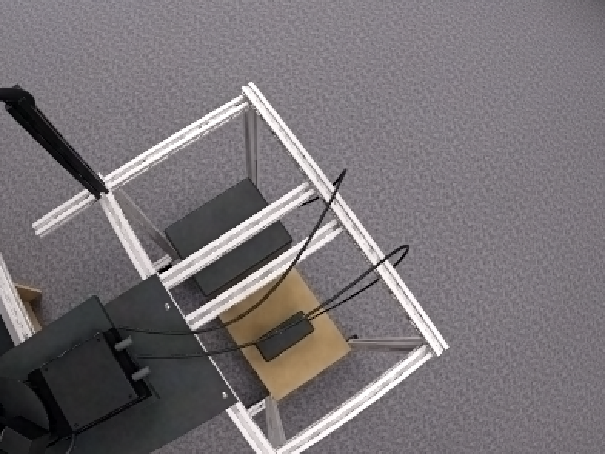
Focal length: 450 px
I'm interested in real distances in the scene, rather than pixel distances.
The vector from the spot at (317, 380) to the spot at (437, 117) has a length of 0.9 m.
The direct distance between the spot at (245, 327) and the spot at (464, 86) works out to 1.0 m.
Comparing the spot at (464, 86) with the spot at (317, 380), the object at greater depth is the spot at (464, 86).
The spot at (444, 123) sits 1.4 m from the camera.
